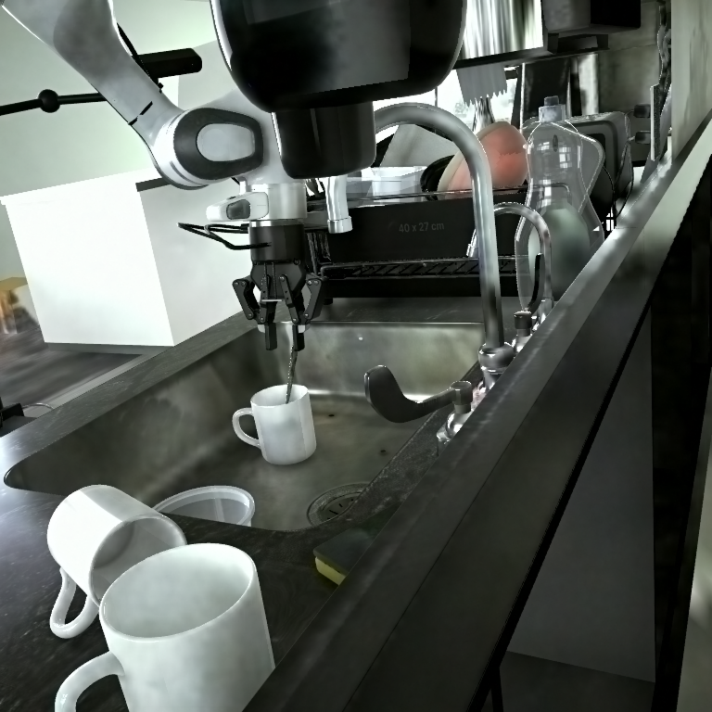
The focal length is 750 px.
| measured depth of the white cup at (286, 428) | 98.7 cm |
| pixel (629, 693) camera range | 133.9 cm |
| farther object (the faucet lever at (393, 402) | pixel (620, 225)) | Pixel (620, 225) |
| more distant: pixel (393, 448) or pixel (521, 685) | Pixel (521, 685) |
| foreground pick, pixel (362, 159) vs pixel (121, 485) | Pixel (362, 159) |
| pixel (193, 355) z distance from camera | 106.0 cm |
